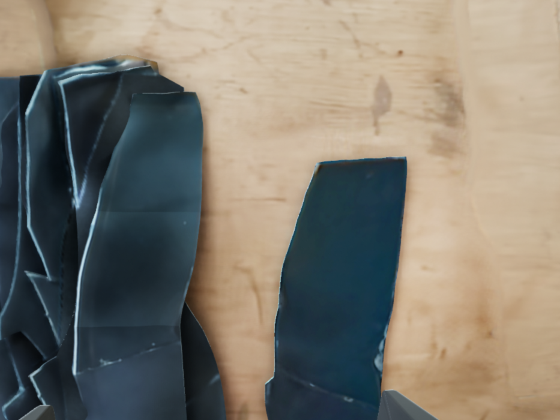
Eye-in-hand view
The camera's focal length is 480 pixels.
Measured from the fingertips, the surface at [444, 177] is 6.6 in away.
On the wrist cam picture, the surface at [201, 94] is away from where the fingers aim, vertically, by 2.1 in up.
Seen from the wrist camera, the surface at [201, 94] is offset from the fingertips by 0.3 in to the left.
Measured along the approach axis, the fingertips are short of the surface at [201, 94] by 5.6 in.
